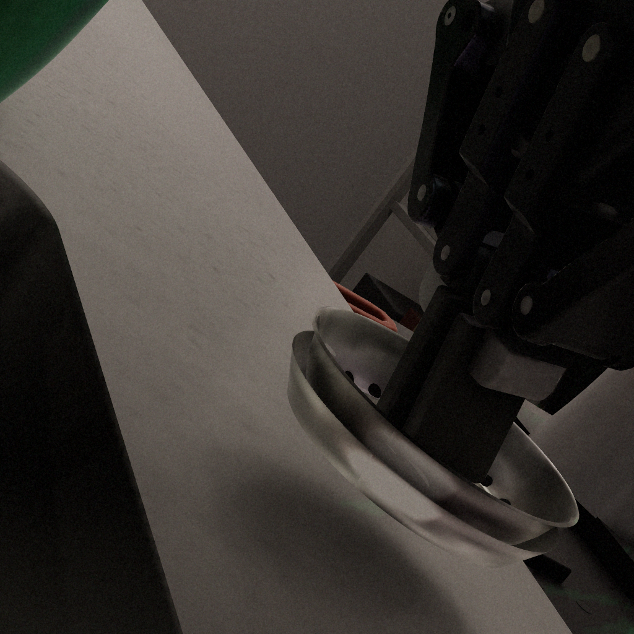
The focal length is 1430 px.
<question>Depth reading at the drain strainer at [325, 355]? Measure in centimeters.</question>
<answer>31.7 cm.</answer>
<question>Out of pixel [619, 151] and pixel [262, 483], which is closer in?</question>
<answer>Pixel [619, 151].</answer>
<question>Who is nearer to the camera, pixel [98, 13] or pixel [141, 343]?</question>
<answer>Pixel [141, 343].</answer>
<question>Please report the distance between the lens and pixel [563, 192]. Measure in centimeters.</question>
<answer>30.7 cm.</answer>
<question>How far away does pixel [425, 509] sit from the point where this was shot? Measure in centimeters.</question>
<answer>30.2 cm.</answer>
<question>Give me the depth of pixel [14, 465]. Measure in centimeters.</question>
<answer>33.9 cm.</answer>
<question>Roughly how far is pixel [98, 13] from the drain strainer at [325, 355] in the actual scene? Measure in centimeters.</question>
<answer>52.7 cm.</answer>
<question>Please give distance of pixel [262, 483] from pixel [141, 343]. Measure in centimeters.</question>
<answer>5.4 cm.</answer>
